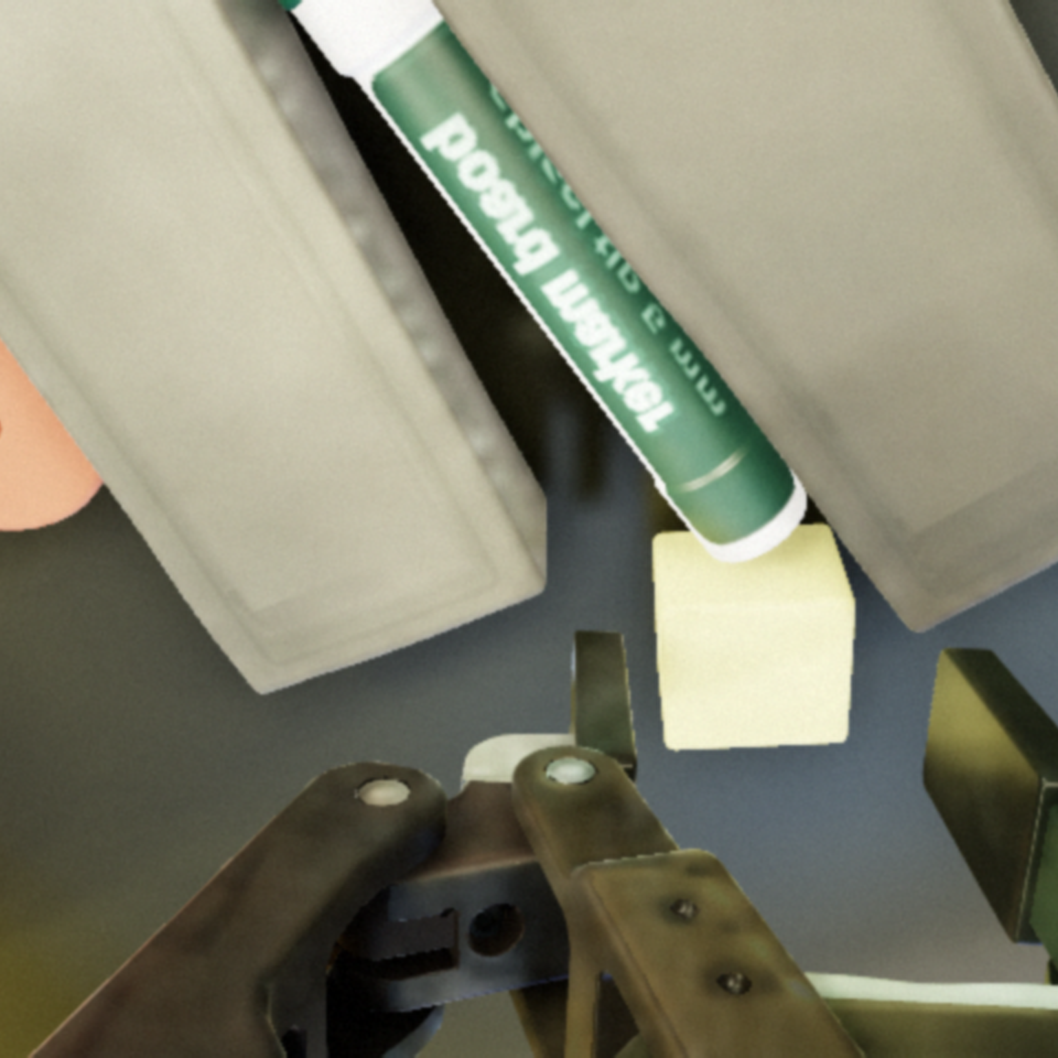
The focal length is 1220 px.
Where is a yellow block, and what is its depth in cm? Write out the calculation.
Position in the image: (772, 640)
Edges: (657, 641), (852, 632)
Apparent size = √((852 - 657)² + (641 - 632)²) = 195 px
Real size ≈ 2.8 cm
Distance from the camera = focal length × real size / apparent size = 1220 × 2.8 / 195 = 17.5 cm
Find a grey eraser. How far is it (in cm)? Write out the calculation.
Position in the image: (197, 298)
Edges: (28, 378), (350, 134)
Apparent size = √((350 - 28)² + (378 - 134)²) = 404 px
Real size ≈ 5.1 cm
Distance from the camera = focal length × real size / apparent size = 1220 × 5.1 / 404 = 15.4 cm
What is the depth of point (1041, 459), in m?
0.156
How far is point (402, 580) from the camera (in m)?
0.170
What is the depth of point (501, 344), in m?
0.179
